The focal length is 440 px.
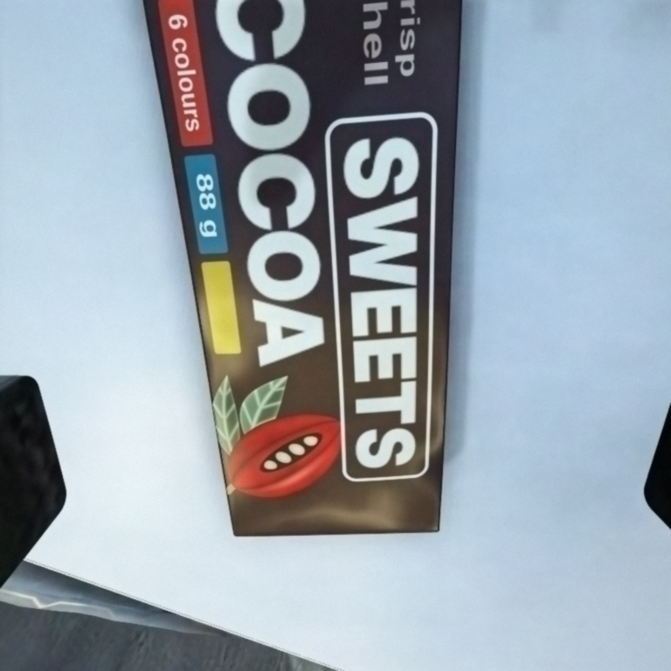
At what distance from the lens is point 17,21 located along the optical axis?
106 millimetres

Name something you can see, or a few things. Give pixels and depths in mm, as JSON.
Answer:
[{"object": "brown candy box", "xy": [324, 254], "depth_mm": 105}]

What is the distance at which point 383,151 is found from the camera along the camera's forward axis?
98mm

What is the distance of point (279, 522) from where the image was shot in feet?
0.438

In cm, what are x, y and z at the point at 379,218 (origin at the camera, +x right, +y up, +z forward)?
(1.0, 2.7, 10.3)

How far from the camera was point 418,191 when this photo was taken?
0.102 meters

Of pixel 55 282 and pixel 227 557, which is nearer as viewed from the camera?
pixel 55 282

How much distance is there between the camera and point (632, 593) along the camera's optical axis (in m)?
0.175

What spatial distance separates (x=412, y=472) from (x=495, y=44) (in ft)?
0.368

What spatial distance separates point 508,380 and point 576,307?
0.096 ft

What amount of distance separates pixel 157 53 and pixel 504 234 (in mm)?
95

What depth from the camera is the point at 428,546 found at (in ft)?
0.545

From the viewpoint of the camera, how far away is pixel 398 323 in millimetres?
112

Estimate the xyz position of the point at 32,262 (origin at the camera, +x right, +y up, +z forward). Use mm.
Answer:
(-86, 21, 127)

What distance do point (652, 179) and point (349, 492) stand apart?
4.69 inches

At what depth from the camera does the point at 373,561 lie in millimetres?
169

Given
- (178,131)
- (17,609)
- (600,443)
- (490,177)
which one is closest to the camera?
(178,131)

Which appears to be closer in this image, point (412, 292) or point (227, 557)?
point (412, 292)
